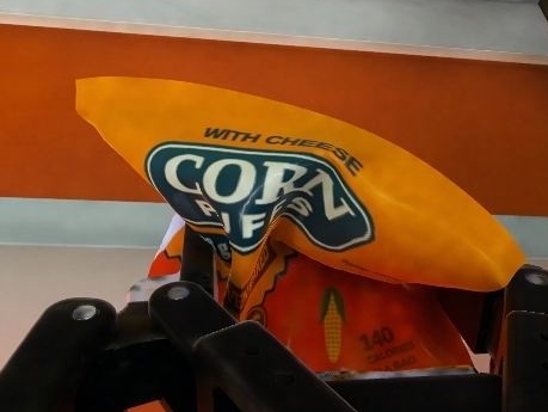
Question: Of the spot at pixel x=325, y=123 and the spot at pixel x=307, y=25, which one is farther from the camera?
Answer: The spot at pixel x=307, y=25

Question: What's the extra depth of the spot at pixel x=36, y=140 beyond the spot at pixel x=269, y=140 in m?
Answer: Approx. 0.407 m

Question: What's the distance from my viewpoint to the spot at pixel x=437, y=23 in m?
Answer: Approx. 0.730 m

